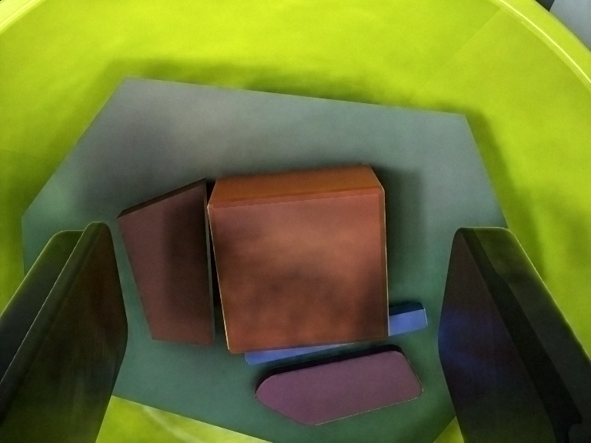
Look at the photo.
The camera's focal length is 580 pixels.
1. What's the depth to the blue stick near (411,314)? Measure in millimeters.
101 mm
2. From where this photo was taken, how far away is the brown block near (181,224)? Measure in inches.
3.7 in
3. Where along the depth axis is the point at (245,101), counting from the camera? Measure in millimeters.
91 mm
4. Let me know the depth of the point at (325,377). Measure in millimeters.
106 mm
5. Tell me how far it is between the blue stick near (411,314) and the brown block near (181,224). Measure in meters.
0.042 m
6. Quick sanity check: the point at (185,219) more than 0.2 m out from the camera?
nope
